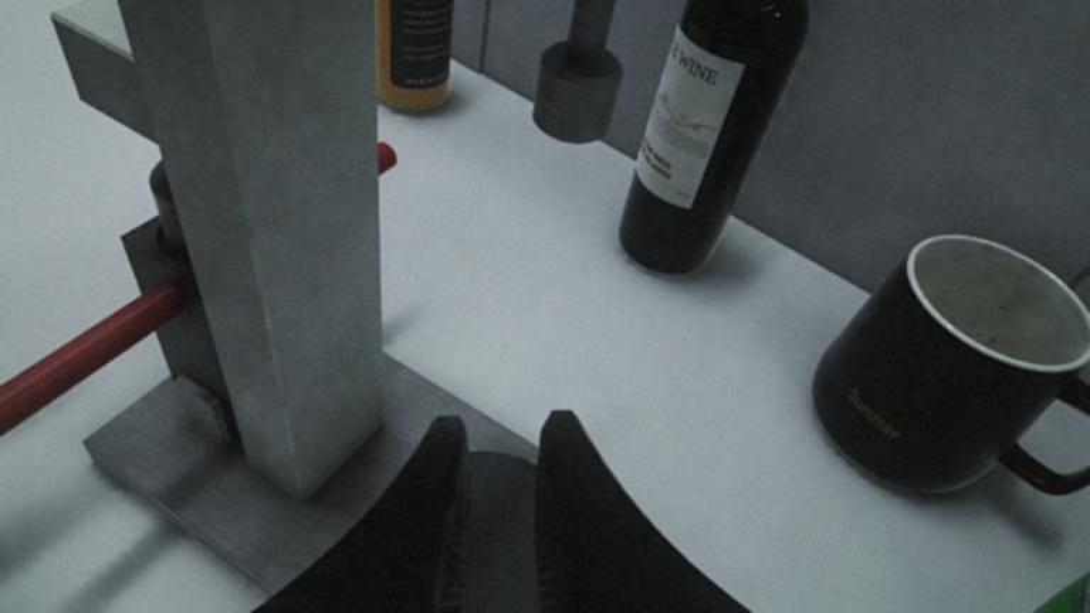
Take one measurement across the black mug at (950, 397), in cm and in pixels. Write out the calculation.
True size ≈ 12.1 cm
Edges: (950, 235), (950, 490)
Size in pixels = 490 - 235 = 255 px
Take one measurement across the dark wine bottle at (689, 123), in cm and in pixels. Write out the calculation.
True size ≈ 6.0 cm
Edges: (651, 111), (761, 145)
Size in pixels = sqrt((761 - 651)^2 + (145 - 111)^2) = 115 px
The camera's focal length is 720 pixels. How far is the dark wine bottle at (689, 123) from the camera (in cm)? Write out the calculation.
Depth = focal length * true size / size in pixels = 720 * 6.0 / 115 = 37.6 cm
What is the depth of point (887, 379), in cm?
32.5
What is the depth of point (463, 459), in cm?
10.2
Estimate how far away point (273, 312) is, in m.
0.208
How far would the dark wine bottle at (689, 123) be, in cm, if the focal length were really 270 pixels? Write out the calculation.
Depth = focal length * true size / size in pixels = 270 * 6.0 / 115 = 14.1 cm
